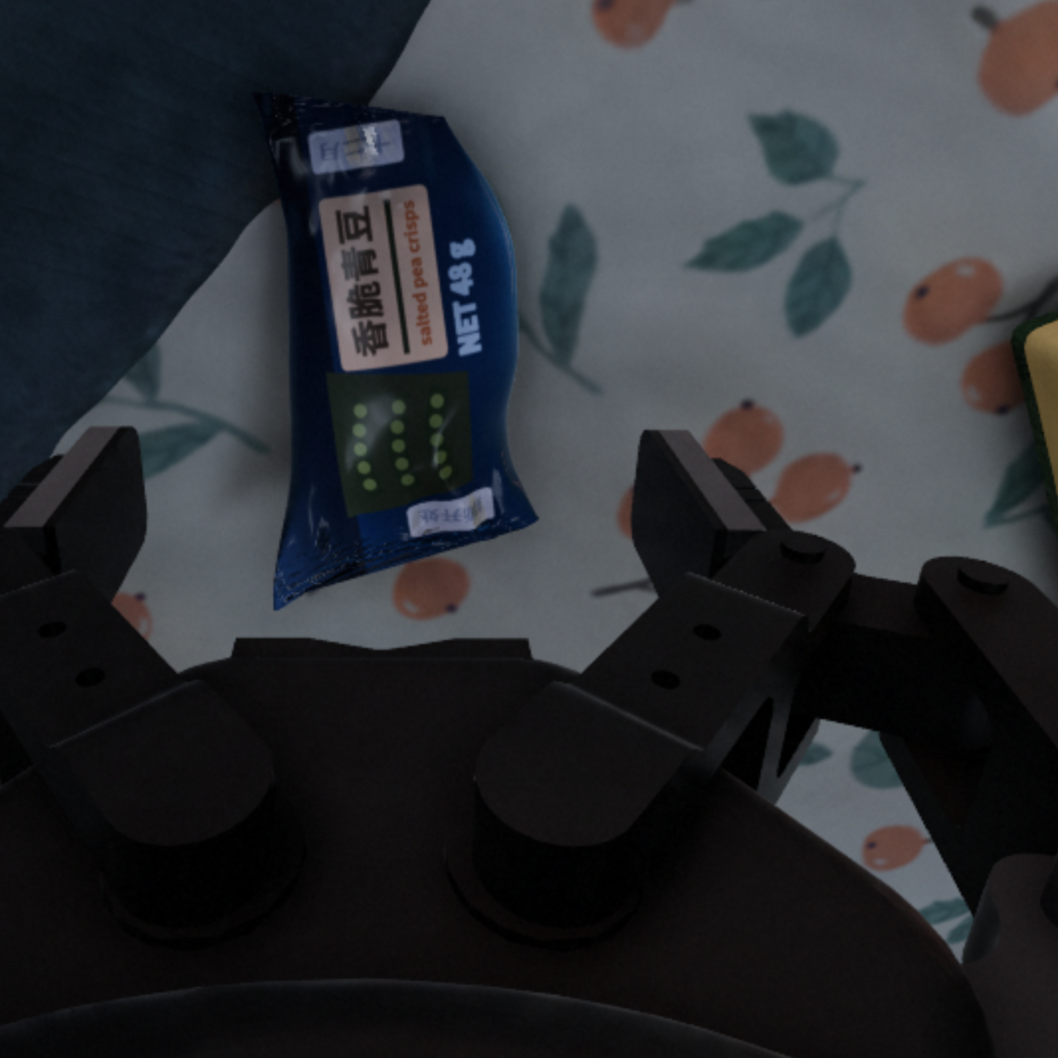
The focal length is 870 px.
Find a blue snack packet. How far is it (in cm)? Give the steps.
Pixel: (417, 272)
Edge pixels: (386, 109), (406, 562)
Apparent size = sqrt((406 - 386)^2 + (562 - 109)^2) = 453 px
Real size: about 10.7 cm
Depth = focal length * real size / apparent size = 870 * 10.7 / 453 = 20.5 cm
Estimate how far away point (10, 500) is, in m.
0.128
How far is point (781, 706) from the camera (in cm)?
8.8
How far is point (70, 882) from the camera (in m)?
0.064
